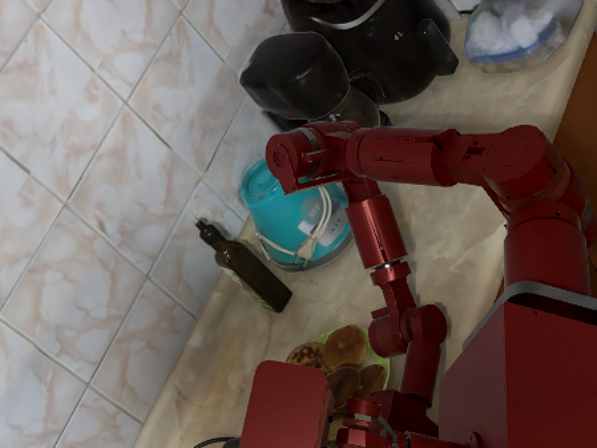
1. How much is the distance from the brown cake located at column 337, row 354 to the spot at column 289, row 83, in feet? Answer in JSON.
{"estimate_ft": 1.5}
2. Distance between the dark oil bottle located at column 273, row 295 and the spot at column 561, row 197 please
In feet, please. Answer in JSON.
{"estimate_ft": 2.2}
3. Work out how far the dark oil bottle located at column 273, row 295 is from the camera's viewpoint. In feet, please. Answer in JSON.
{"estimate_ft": 5.8}
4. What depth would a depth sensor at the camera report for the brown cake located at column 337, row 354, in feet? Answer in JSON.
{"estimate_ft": 5.3}
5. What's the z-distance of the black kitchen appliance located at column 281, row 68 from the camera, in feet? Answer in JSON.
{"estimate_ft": 5.8}
